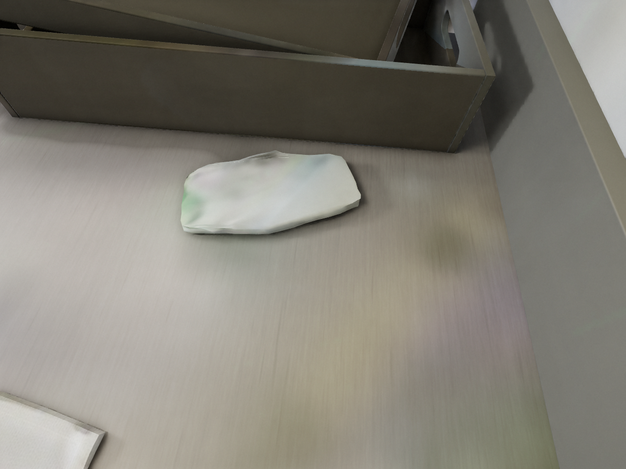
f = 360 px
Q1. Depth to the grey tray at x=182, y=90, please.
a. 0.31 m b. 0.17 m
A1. a

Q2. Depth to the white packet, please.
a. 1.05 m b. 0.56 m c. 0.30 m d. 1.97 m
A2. c

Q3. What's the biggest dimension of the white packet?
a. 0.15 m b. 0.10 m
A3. a

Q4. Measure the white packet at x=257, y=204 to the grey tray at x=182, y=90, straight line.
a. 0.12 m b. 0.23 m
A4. a

